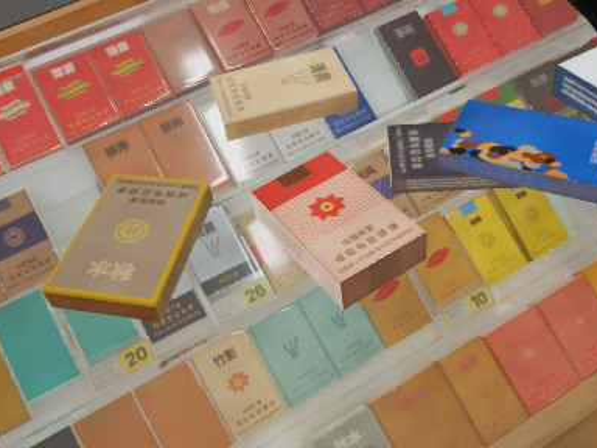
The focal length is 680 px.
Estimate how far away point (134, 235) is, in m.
0.375
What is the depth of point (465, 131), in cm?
38.2
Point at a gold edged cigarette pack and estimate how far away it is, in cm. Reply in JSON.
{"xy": [139, 218], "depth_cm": 38.5}
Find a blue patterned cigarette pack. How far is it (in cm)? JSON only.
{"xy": [576, 173], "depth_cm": 34.6}
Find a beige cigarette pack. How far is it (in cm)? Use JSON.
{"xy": [271, 87], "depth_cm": 45.6}
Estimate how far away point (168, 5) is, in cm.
70.6
